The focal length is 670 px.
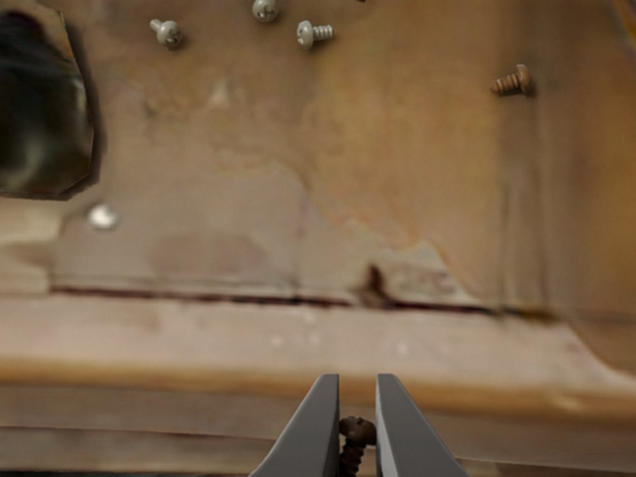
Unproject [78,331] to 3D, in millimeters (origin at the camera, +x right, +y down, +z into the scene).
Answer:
(-61, 24, 171)

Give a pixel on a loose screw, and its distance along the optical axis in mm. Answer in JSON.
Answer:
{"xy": [356, 432], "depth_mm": 111}

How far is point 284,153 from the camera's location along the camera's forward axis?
7.42 inches

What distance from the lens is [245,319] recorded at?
17.0cm

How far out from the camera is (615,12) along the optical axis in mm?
200

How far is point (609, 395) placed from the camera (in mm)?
161

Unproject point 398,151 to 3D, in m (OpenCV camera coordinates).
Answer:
(0.023, -0.024, 0.187)

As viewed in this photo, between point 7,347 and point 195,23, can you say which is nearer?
point 7,347

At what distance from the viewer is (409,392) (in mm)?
166

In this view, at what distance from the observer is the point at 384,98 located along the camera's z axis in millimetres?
193

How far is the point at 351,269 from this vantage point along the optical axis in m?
0.18

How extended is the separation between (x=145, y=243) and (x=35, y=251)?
0.03 m

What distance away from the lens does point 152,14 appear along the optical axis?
206 millimetres

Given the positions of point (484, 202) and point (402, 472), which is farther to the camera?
point (484, 202)

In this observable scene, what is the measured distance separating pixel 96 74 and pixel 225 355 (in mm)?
95

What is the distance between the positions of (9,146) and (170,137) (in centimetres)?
4.2

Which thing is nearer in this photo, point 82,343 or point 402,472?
point 402,472

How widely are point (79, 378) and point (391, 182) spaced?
0.10 m
